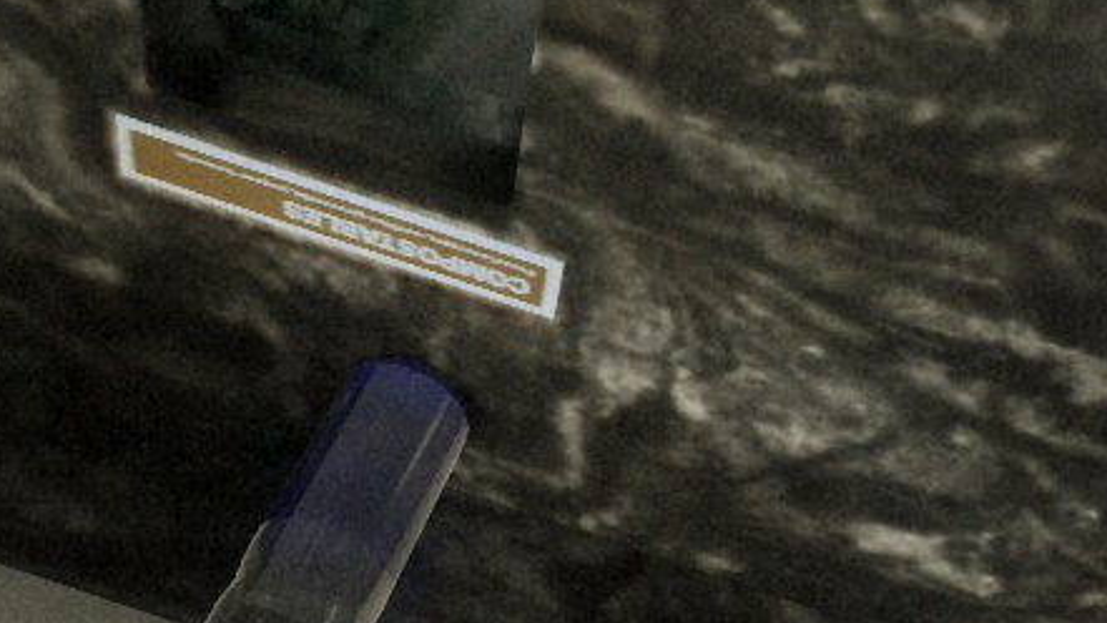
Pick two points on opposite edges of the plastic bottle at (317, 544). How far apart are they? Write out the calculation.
Actual size ≈ 5.6 cm
Opposite edges: (266, 515), (392, 587)
Size in the image = √((392 - 266)² + (587 - 515)²) = 145 px
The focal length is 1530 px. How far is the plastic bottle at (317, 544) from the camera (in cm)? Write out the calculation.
Distance from the camera = focal length × actual size / size in the image = 1530 × 5.6 / 145 = 59.1 cm
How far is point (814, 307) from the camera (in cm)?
57.4
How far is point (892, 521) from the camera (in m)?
0.654
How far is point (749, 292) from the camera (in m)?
0.577
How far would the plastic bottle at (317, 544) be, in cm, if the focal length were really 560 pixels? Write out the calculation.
Distance from the camera = focal length × actual size / size in the image = 560 × 5.6 / 145 = 21.6 cm
